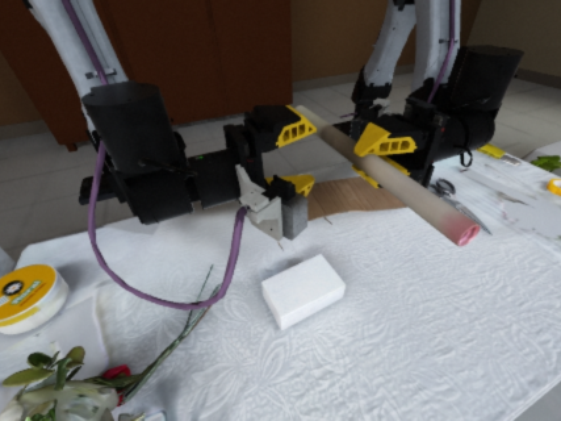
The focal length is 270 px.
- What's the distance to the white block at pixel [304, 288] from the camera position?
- approx. 35.6 cm
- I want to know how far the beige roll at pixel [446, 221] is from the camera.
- approx. 21.9 cm
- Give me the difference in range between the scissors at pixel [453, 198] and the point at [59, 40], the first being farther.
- approx. 26.2 cm
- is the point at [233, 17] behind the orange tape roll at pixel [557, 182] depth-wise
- yes
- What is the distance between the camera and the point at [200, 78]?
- approx. 169.5 cm
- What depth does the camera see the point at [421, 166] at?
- approx. 32.2 cm
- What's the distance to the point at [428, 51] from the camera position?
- approx. 39.0 cm
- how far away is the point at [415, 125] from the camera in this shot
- approx. 30.8 cm
